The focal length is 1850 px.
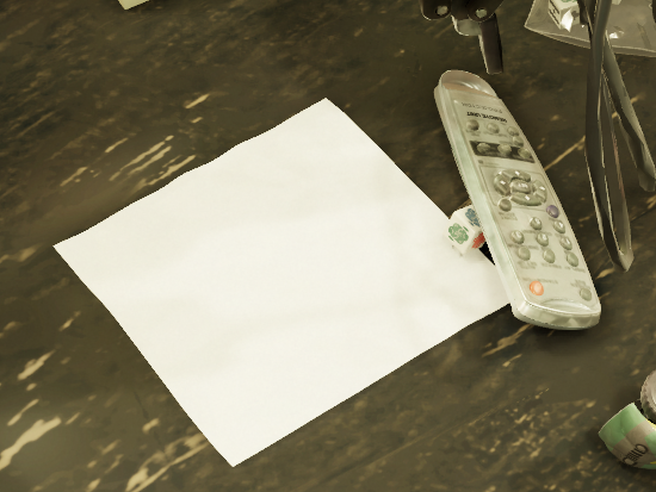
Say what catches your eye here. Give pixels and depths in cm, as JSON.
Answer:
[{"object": "silver remote", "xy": [537, 230], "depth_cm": 88.6}, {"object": "white paper", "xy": [284, 301], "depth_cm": 89.7}]

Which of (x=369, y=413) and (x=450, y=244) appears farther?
(x=450, y=244)

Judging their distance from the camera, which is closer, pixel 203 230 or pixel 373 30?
pixel 203 230

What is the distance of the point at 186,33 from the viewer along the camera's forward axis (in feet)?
3.357

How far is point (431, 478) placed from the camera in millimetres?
830

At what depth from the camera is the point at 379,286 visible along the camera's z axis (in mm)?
898

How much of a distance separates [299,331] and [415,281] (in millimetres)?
62

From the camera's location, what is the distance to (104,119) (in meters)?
0.986

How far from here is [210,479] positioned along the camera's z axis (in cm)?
83.9

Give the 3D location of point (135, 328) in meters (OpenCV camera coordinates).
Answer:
(-0.093, 0.040, 0.894)

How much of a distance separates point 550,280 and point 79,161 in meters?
0.262

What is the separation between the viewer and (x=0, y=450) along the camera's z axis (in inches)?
33.75

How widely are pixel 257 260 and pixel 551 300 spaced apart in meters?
0.151

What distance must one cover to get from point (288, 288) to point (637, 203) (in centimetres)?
18.1

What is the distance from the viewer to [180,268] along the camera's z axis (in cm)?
91.5

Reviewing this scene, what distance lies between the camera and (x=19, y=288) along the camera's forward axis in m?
0.917

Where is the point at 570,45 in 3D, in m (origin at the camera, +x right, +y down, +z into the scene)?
(0.131, -0.108, 0.996)

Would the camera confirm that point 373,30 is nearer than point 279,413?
No
